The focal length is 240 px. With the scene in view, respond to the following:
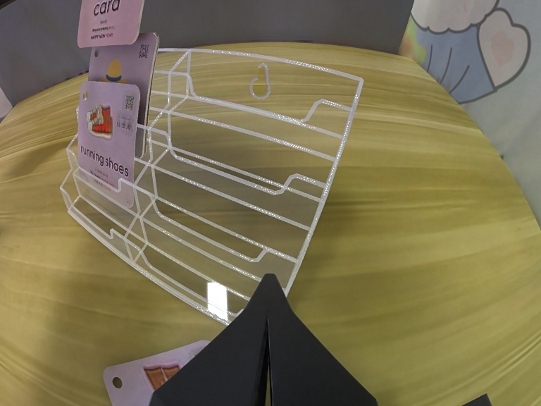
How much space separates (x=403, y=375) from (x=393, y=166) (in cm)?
16.3

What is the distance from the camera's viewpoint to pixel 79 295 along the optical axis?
0.123m

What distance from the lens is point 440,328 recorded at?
0.114 m

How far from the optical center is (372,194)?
174 millimetres

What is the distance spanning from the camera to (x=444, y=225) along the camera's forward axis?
0.516ft

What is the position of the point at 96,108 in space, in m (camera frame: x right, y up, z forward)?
(-0.120, 0.064, 0.126)

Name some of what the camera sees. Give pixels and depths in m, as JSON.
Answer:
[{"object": "clear plastic card rack", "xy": [206, 213], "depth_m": 0.130}]

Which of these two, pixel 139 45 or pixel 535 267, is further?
pixel 535 267

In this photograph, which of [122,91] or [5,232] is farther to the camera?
[5,232]

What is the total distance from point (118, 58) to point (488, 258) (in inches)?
12.30

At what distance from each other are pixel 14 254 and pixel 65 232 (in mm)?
81

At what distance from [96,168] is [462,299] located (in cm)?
28.1

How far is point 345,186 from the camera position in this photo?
17.7cm

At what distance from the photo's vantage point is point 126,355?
0.347 feet

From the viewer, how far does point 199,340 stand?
116mm

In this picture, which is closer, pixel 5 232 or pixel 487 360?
pixel 487 360

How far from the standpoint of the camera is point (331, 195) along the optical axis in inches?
6.79

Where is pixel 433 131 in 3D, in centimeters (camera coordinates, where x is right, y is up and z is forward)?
(18.9, 8.3, 22.6)
